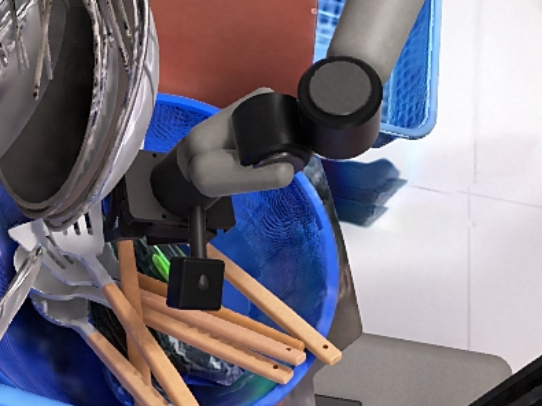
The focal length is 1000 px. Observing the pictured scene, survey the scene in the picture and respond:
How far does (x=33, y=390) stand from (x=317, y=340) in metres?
0.26

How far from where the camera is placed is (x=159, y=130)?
0.99 meters

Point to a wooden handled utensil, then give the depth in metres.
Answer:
[247,290], 0.895 metres

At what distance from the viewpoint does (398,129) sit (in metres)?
1.54

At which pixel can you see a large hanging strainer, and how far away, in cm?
(146, 88), 58.3 cm

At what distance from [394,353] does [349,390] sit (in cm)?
11.0

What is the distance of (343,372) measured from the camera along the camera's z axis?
1699mm

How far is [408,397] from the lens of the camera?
1.70 m

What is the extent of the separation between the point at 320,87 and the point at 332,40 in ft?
0.18

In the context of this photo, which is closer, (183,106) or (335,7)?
(183,106)

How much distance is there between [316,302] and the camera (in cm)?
90.3

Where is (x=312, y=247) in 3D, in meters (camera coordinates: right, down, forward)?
(0.038, 0.042, 0.937)

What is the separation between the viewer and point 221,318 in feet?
2.88

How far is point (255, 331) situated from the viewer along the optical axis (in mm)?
866

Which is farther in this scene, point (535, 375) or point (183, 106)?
point (535, 375)

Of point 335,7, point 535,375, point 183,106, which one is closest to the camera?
point 183,106

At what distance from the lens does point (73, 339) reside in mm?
969

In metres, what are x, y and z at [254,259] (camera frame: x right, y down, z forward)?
(-0.017, 0.058, 1.015)

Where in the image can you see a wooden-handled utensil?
(221, 346)

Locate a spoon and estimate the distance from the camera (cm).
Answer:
(62, 309), 96.5 cm

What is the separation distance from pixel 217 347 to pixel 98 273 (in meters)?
0.14
